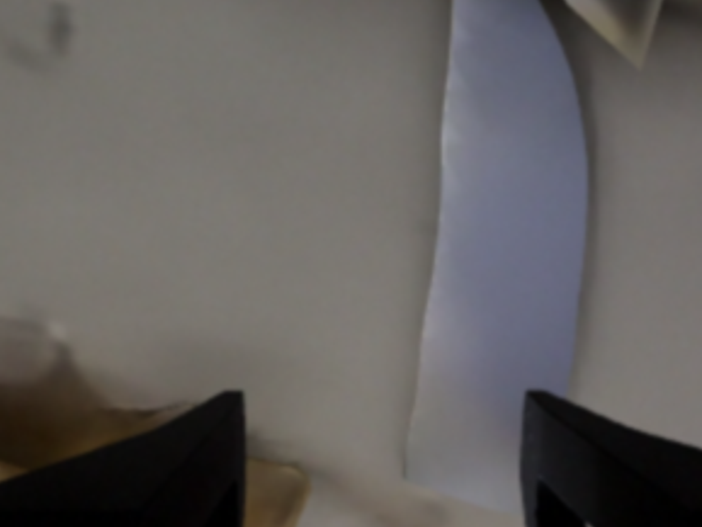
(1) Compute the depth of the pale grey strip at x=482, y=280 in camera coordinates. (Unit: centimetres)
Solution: 22.1
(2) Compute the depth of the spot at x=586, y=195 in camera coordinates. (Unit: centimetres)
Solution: 20.6
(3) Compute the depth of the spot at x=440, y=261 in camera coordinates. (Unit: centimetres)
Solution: 21.9
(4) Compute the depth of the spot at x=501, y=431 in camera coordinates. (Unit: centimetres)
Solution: 24.9
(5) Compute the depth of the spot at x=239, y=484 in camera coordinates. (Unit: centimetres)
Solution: 17.6
